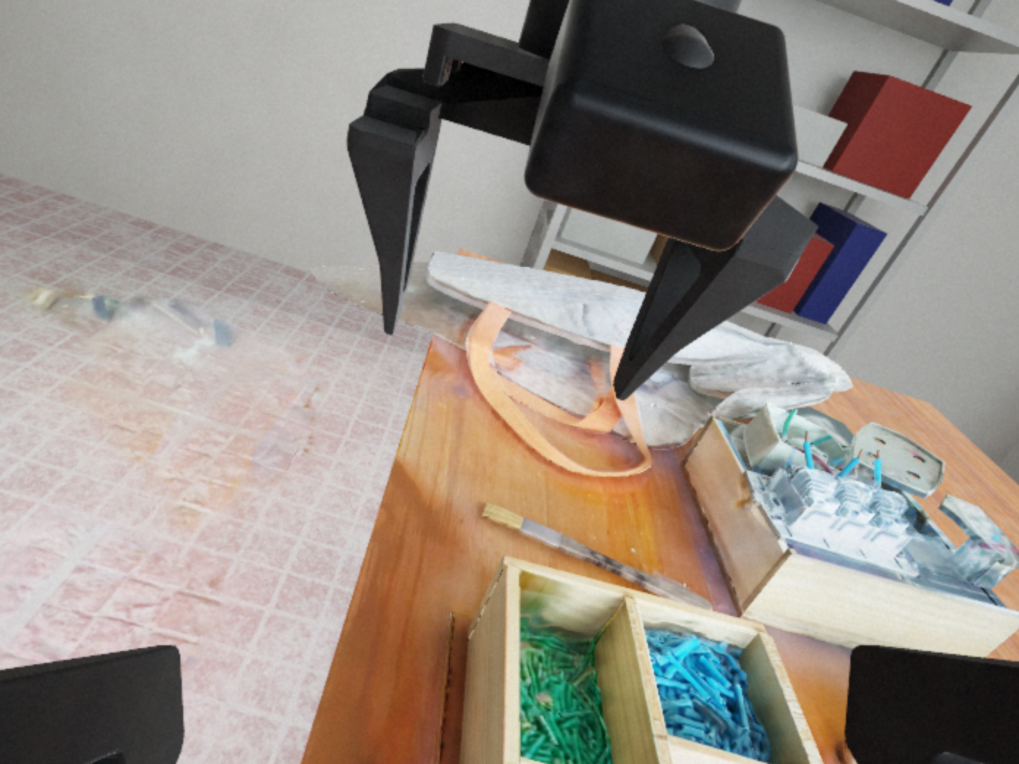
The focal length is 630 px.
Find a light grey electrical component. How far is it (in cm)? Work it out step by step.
Position in the image: (802, 512)
Edges: (824, 552), (850, 460)
Apparent size = sqrt((850 - 824)**2 + (552 - 460)**2) = 96 px
Physical size ~ 6.4 cm
Distance from the camera = focal length * physical size / apparent size = 630 * 6.4 / 96 = 42.0 cm
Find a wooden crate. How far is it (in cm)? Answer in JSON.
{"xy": [830, 616], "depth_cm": 39.9}
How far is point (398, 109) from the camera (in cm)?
19.0
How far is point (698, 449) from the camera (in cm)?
52.2
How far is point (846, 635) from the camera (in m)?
0.407
